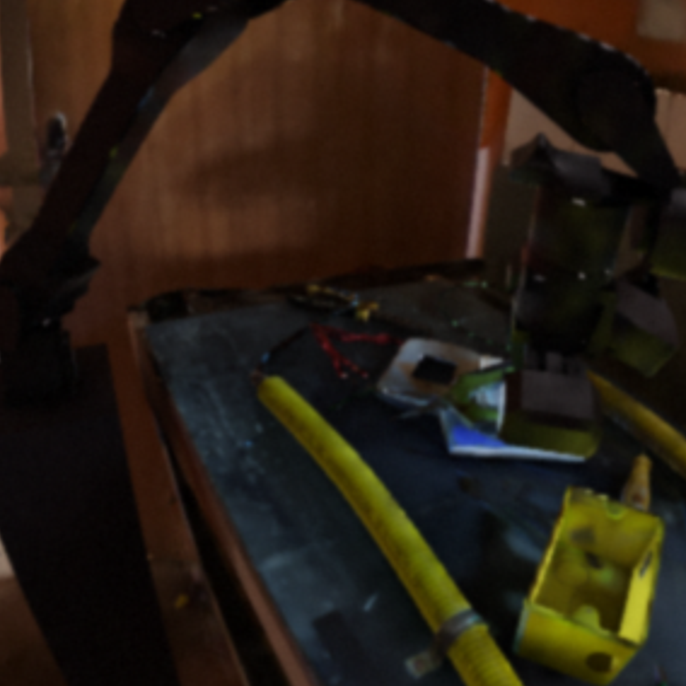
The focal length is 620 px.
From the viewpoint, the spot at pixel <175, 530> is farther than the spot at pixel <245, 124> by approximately 0.429m.
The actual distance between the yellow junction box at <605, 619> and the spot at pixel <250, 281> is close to 0.922m.
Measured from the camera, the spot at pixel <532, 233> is 0.354m away.
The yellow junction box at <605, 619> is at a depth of 0.320m.
